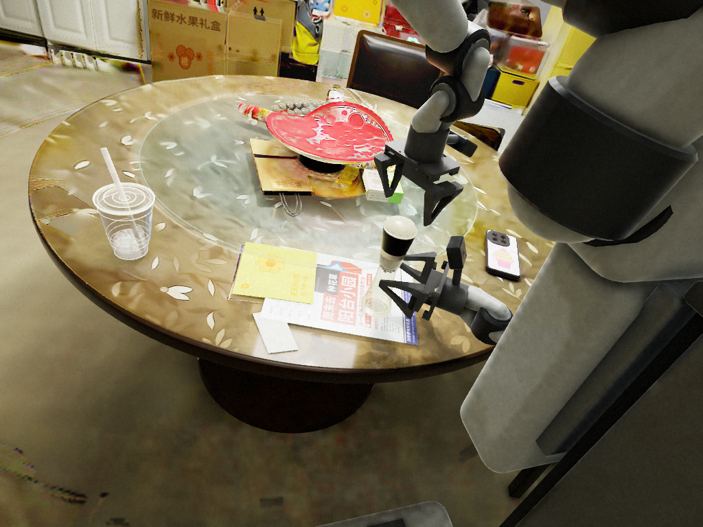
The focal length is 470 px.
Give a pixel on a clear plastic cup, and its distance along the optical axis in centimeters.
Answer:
(132,243), 84.4 centimeters

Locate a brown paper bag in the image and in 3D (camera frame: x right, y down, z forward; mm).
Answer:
(284,165), at (-167, -246, 1178)

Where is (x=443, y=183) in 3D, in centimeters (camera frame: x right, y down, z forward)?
(13.5, -11.7, 68.7)

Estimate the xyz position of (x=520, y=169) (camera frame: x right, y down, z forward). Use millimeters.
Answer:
(102, -57, 287)

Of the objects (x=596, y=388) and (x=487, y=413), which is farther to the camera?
(x=487, y=413)

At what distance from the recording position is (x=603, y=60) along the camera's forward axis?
25.1 cm

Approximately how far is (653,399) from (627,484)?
83mm

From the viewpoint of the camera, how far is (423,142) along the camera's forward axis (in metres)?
0.659

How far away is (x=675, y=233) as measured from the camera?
32.2 cm

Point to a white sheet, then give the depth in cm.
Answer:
[281,336], 79.9 cm

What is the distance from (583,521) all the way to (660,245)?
27.5 centimetres

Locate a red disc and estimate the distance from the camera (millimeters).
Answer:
(330, 133), 1190 millimeters

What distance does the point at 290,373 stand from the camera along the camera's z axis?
0.765 m

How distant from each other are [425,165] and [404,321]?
0.327 metres

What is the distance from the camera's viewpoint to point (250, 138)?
124.8 centimetres

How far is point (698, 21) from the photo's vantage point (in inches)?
8.56

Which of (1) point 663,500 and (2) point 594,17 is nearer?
(2) point 594,17

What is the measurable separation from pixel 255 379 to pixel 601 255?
1.368m

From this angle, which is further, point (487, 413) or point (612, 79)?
point (487, 413)

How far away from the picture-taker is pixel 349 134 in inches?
47.02

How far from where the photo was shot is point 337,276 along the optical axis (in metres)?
0.947
